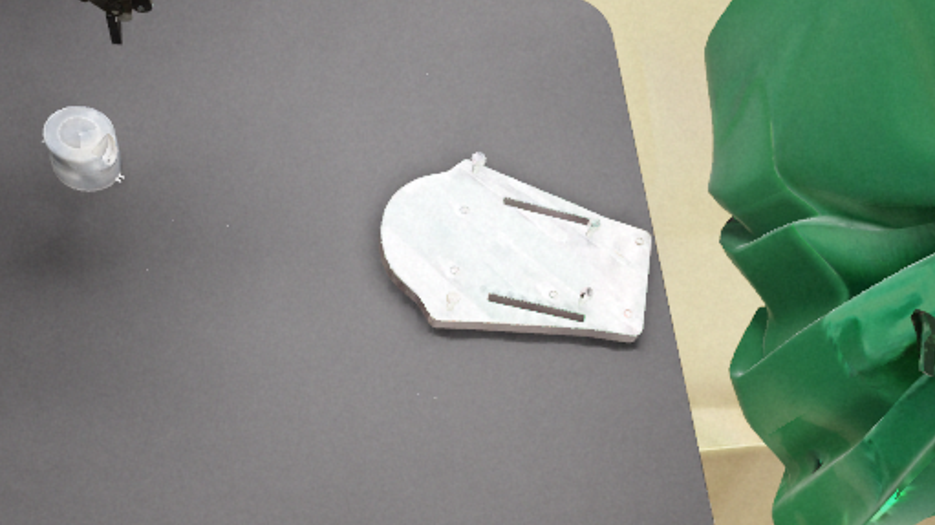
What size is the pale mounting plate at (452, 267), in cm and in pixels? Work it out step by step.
Actual span: about 28.0 cm
Edge pixels: (379, 233), (649, 254)
Span in pixels = sqrt((649 - 379)^2 + (254 - 233)^2) = 271 px
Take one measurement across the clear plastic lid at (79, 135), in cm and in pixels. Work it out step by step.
Actual span: about 7.5 cm
Edge pixels: (72, 106), (93, 189)
Span in pixels = sqrt((93 - 72)^2 + (189 - 106)^2) = 86 px
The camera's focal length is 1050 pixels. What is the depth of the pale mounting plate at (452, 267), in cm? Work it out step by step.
Depth = focal length * actual span / span in pixels = 1050 * 28.0 / 271 = 108.5 cm
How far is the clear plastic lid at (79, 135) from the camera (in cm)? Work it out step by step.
Depth = focal length * actual span / span in pixels = 1050 * 7.5 / 86 = 91.6 cm
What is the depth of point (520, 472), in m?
1.008
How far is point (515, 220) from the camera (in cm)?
107.6
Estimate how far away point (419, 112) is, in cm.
110.9
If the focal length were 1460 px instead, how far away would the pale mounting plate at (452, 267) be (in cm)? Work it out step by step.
Depth = focal length * actual span / span in pixels = 1460 * 28.0 / 271 = 150.8 cm
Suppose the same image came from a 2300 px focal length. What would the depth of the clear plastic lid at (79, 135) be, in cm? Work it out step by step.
Depth = focal length * actual span / span in pixels = 2300 * 7.5 / 86 = 200.6 cm
